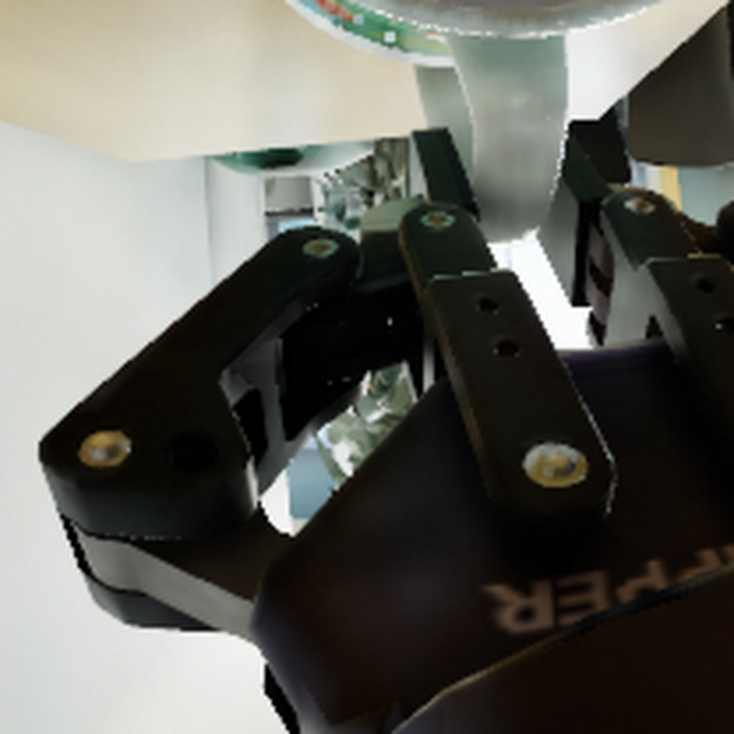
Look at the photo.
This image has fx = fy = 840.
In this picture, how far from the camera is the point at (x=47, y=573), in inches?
~37.7 in.
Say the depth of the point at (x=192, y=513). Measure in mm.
~85 mm.
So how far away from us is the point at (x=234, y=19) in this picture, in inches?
~22.8 in.
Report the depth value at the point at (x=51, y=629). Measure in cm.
~95.0 cm.
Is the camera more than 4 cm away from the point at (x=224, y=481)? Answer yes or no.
Yes.
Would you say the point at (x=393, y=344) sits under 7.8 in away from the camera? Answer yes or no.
Yes.
